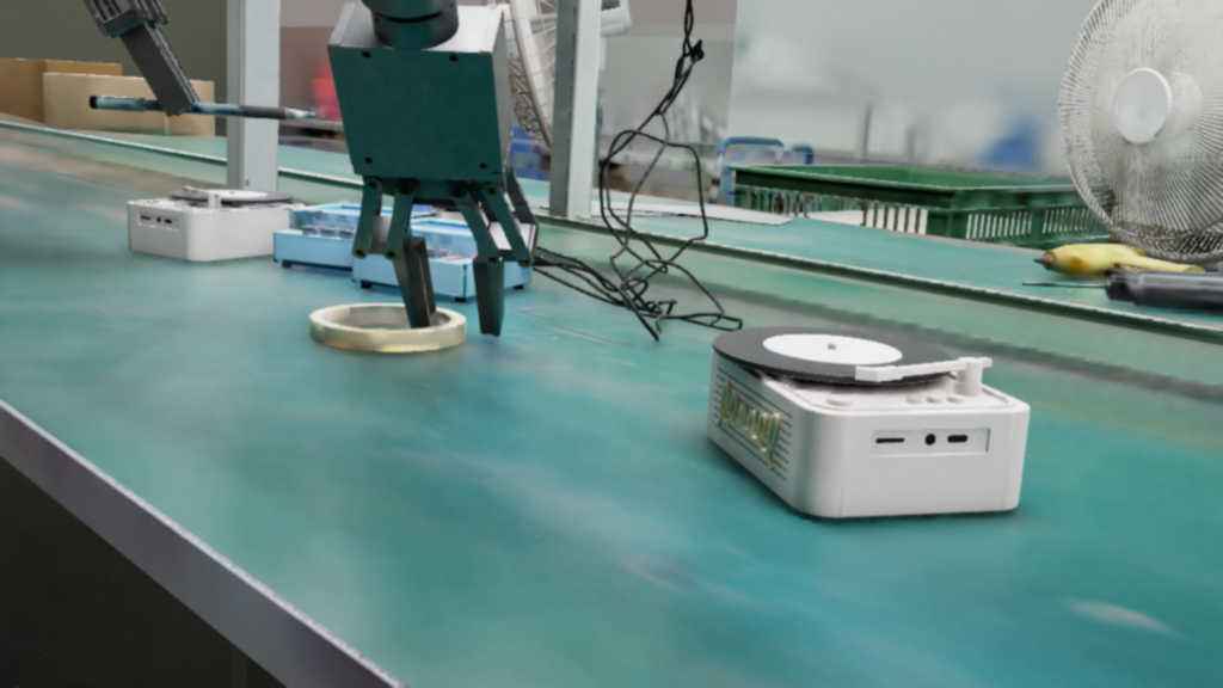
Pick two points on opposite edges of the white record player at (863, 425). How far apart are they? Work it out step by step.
Physical size: about 14.0 cm
Edges: (707, 412), (1025, 439)
Size in pixels = sqrt((1025 - 707)^2 + (439 - 412)^2) = 319 px
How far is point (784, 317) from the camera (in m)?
0.985
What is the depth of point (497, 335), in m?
0.745
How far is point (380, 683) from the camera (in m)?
0.323
